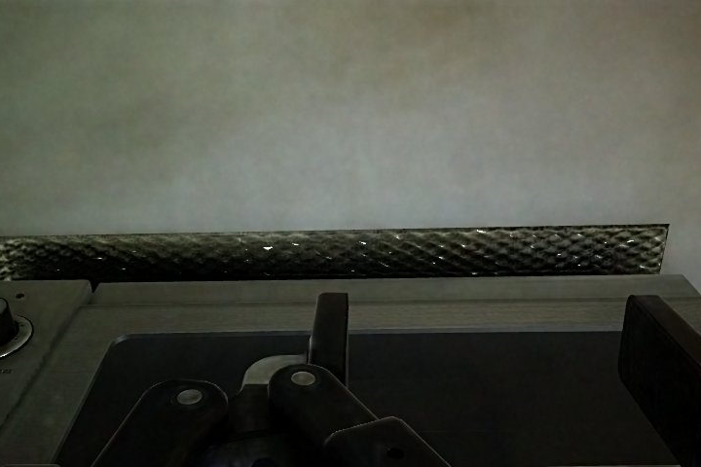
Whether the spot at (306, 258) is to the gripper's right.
nope

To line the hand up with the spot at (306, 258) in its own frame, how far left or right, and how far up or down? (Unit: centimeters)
Move 5.9 centimeters left and 8.0 centimeters down.

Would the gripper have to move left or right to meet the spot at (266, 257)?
From what I can see, left.

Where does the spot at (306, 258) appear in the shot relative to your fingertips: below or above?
The spot at (306, 258) appears above the fingertips in the shot.

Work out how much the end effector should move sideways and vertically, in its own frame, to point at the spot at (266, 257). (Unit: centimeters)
You'd move 8.4 centimeters left and 8.0 centimeters down.

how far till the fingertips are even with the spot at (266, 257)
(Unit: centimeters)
Estimated 25.7 centimeters.

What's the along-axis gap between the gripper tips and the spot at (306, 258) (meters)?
Still 0.257 meters.

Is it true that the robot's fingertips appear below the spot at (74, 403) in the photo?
Nope.

